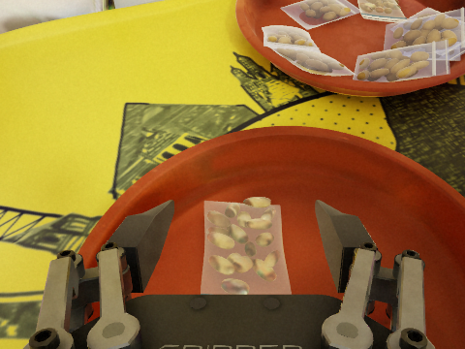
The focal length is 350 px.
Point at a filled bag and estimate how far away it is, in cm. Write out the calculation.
Location: (299, 58)
Opposite edges: (277, 53), (352, 72)
Span in pixels = √((352 − 277)² + (72 − 53)²) = 77 px
Real span ≈ 6.7 cm
Distance from the camera = focal length × real span ÷ span in pixels = 350 × 6.7 ÷ 77 = 30.5 cm
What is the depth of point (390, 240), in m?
0.227
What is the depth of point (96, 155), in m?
0.273
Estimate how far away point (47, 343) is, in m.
0.070
